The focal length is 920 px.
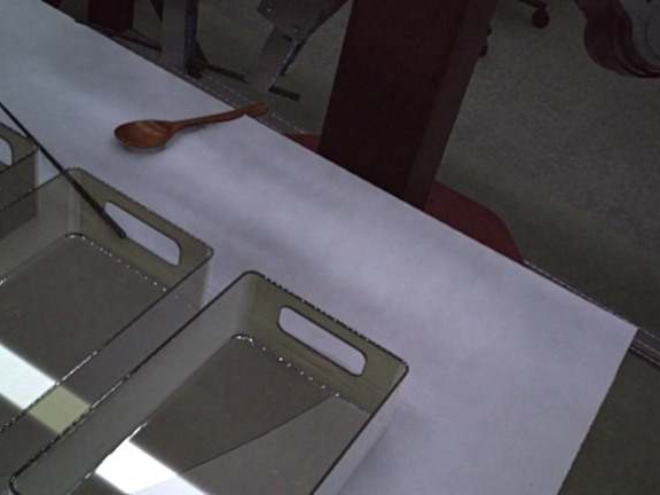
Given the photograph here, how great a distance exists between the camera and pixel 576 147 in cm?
236.0

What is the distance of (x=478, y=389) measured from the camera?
79.4 cm

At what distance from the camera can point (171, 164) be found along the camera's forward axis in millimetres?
936

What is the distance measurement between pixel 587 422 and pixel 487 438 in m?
0.097

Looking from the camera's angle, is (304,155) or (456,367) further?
(304,155)

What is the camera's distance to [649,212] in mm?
2219

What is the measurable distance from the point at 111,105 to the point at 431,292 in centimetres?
39.7

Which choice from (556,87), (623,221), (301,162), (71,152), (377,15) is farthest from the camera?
(556,87)

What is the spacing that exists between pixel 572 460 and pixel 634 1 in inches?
14.48

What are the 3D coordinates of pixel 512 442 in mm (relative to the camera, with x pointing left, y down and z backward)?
(-151, 161, -757)

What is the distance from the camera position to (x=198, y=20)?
93.50 inches

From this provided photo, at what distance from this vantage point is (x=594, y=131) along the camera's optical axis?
243.9 cm

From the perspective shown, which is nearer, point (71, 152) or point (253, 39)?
point (71, 152)

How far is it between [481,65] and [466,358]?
1.864 m

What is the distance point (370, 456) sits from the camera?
0.721m

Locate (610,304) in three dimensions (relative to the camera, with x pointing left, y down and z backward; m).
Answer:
(-0.589, 0.119, -1.926)

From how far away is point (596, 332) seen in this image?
87.2cm
